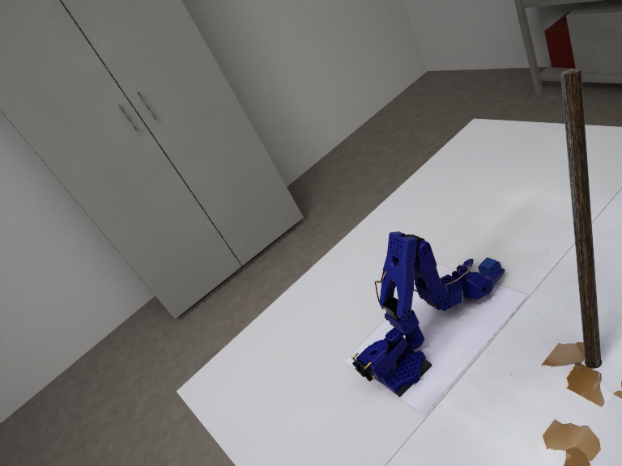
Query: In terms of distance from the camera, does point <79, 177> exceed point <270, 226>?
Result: no
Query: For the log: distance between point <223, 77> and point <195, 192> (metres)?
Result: 0.58
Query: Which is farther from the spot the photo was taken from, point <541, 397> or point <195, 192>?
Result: point <195, 192>
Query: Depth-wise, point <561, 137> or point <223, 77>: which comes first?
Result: point <561, 137>
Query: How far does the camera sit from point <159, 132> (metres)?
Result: 2.44
